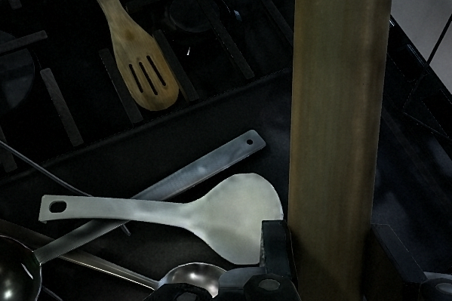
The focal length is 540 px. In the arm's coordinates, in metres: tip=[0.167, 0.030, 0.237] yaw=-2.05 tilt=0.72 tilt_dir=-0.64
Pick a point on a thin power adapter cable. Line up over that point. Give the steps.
Thin power adapter cable: at (440, 40)
Going straight down, the gripper lands: below the picture
Gap right in the picture ≈ 0.212 m
Gap up in the picture ≈ 0.282 m
Picture right, in the arm's axes = (cos(yaw), sin(yaw)) = (cos(-2.05), sin(-2.05)) = (-0.461, -0.887)
Picture up, in the arm's axes = (-sin(yaw), cos(yaw)) = (0.887, -0.461)
Move = gap right · picture right + gap up · picture up = 0.212 · (-0.461, -0.887) + 0.282 · (0.887, -0.461) = (0.152, -0.318) m
New position = tip + move = (0.167, 0.030) + (0.152, -0.318) = (0.319, -0.288) m
Length of the move = √(0.152² + (-0.318)²) = 0.352 m
Lined up already (within 0.02 m)? 0.352 ≥ 0.02, so no
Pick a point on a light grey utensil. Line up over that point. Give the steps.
Light grey utensil: at (213, 213)
Going straight down, the gripper lands: below the picture
Gap right in the picture ≈ -0.003 m
Gap up in the picture ≈ 0.106 m
Picture right, in the arm's axes = (cos(yaw), sin(yaw)) = (cos(-2.05), sin(-2.05)) = (-0.461, -0.887)
Picture up, in the arm's axes = (-sin(yaw), cos(yaw)) = (0.887, -0.461)
Move = gap right · picture right + gap up · picture up = -0.003 · (-0.461, -0.887) + 0.106 · (0.887, -0.461) = (0.095, -0.046) m
New position = tip + move = (0.167, 0.030) + (0.095, -0.046) = (0.262, -0.016) m
Length of the move = √(0.095² + (-0.046)²) = 0.106 m
Lined up already (within 0.02 m)? 0.106 ≥ 0.02, so no
